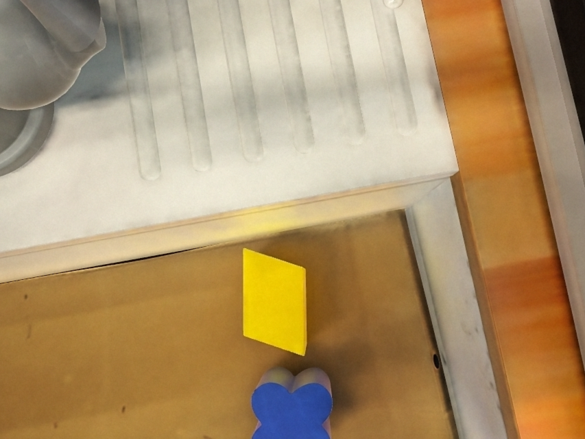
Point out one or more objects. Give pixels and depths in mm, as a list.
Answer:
- yellow block (263, 298): 213 mm

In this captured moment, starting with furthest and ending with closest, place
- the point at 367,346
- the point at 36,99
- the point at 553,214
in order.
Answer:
the point at 367,346 > the point at 553,214 > the point at 36,99

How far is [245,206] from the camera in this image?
6.54 inches

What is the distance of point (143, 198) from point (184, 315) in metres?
0.105

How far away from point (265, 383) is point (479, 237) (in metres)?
0.111

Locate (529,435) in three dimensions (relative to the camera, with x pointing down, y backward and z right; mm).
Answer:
(70, -152, 77)

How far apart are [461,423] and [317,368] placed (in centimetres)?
7.4

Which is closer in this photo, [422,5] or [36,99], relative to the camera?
[36,99]

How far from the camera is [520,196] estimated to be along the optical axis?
0.161 m

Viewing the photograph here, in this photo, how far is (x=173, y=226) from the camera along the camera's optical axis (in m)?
0.180

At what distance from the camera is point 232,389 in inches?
9.68

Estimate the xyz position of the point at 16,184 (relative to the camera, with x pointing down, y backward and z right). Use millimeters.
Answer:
(-12, -171, -97)

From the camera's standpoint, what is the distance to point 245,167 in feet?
0.550

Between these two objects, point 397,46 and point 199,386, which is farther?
point 199,386

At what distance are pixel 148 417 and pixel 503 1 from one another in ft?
0.801

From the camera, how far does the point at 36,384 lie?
0.842 feet

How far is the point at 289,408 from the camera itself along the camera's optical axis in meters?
0.208

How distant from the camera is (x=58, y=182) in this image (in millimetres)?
171
